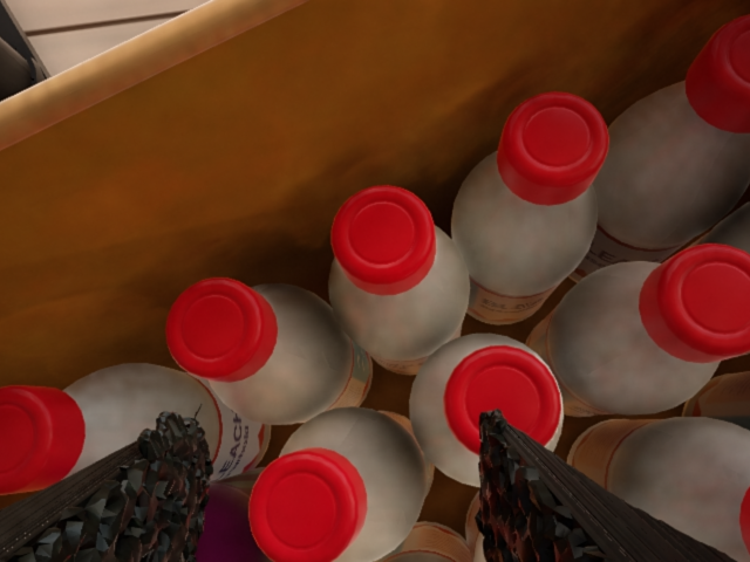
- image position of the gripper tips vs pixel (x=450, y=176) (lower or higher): lower
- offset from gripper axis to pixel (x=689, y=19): 111 mm to the right, 69 mm up
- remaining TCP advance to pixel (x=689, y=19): 135 mm
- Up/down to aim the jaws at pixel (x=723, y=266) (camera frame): up
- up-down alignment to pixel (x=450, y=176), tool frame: 13 mm up
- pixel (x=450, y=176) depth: 226 mm
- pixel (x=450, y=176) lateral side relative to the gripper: right
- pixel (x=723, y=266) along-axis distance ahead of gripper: 53 mm
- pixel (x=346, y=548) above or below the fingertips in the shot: below
